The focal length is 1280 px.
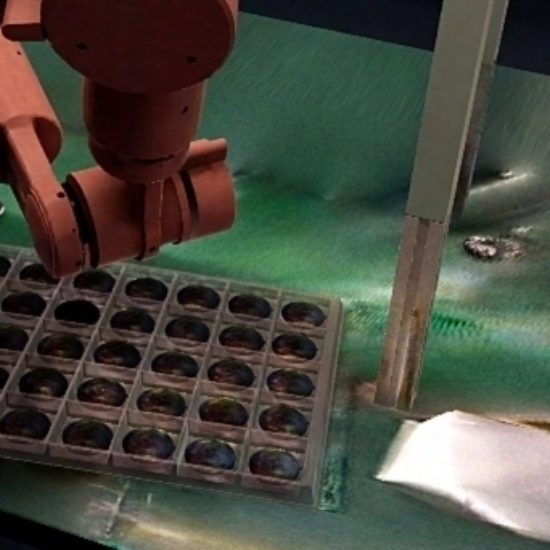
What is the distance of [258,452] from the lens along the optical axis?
110.3cm

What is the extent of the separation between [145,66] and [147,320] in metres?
0.71

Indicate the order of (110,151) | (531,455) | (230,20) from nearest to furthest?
(230,20), (110,151), (531,455)

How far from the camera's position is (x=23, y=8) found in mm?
559

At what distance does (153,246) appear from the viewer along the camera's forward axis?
2.812 feet

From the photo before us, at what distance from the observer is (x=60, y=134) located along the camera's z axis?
2.933 ft

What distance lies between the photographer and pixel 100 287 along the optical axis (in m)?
1.30

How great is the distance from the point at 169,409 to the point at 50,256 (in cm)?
34.1

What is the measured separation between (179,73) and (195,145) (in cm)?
27.5

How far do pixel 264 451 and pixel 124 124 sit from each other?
0.44 meters

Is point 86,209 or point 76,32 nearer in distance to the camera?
point 76,32

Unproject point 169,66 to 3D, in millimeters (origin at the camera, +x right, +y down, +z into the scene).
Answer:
(-47, -92, 570)

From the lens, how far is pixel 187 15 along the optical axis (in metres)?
0.54

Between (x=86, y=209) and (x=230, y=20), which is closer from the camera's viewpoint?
(x=230, y=20)

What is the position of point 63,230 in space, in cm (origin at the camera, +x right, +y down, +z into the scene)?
(-13.6, -2.8, 82.1)

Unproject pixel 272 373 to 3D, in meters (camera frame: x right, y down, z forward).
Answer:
(-0.002, 0.094, 1.207)

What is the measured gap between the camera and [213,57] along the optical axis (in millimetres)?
564

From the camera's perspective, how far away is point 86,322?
1.25m

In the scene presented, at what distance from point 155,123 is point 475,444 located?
49.3 cm

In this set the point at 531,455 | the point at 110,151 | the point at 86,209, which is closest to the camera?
the point at 110,151

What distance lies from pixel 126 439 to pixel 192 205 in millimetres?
320

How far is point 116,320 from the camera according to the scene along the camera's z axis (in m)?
1.26
